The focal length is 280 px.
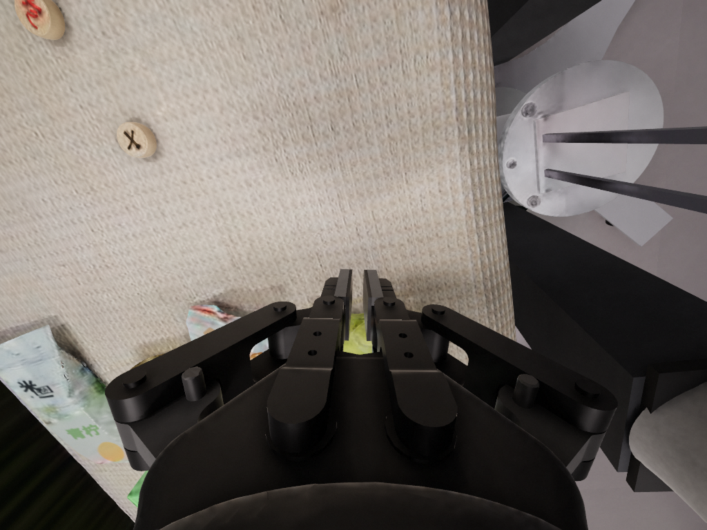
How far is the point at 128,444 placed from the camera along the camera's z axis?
0.071 metres

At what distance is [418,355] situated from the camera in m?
0.076

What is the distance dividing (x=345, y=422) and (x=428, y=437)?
0.019 m

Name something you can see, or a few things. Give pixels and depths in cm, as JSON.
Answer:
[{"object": "small wooden disc", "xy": [32, 13], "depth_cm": 18.8}]

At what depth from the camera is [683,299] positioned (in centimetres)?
34.0

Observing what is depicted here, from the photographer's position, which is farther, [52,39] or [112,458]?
[112,458]

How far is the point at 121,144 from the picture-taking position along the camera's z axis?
21.7cm

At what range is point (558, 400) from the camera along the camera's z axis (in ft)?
0.235

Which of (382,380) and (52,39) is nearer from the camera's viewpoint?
(382,380)

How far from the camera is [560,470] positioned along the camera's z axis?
0.178ft

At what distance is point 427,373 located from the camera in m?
0.066

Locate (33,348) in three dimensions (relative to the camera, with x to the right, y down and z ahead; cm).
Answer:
(-34.2, 9.0, 30.4)

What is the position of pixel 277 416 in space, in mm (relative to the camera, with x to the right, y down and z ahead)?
(-14, 29, 54)

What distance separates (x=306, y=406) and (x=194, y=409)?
37 millimetres

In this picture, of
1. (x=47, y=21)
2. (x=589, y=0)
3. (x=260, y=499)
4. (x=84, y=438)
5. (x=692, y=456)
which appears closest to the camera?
(x=260, y=499)

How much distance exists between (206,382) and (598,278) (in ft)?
1.710

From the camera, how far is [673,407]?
0.833 feet

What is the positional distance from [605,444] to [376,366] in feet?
1.376
